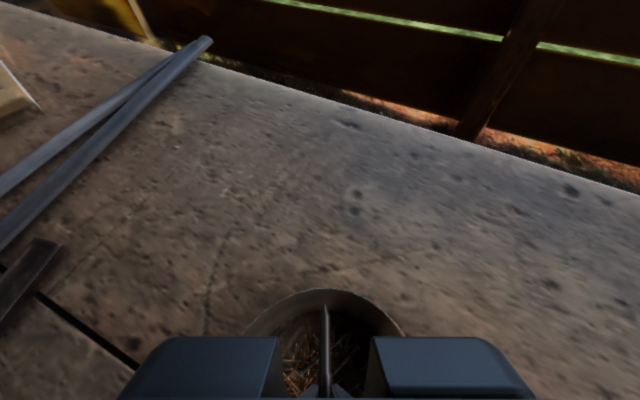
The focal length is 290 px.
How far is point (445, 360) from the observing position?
0.041 m

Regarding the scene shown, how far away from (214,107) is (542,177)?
1.189 feet

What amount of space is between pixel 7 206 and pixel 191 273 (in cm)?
20.9

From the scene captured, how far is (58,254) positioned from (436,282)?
31.1 cm

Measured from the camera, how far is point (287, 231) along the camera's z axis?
0.822 ft

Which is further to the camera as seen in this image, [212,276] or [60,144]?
[60,144]

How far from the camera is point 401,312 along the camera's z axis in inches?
8.30

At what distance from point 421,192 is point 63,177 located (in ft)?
1.135

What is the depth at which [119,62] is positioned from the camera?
40.9cm

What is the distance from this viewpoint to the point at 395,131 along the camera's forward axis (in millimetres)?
316

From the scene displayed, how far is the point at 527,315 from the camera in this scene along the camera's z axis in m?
0.207

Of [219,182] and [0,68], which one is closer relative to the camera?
[219,182]

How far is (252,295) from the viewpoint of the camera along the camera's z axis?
0.725 ft

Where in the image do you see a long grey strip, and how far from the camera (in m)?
(103, 137), 0.304 m

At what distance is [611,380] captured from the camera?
0.605 ft

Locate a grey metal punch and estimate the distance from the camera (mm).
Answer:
[323, 362], 140 mm

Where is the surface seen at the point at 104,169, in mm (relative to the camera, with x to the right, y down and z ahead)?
(-225, -32, 298)

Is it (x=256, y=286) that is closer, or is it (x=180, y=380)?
(x=180, y=380)

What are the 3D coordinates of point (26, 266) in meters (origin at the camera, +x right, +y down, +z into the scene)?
(-0.236, 0.054, 0.230)
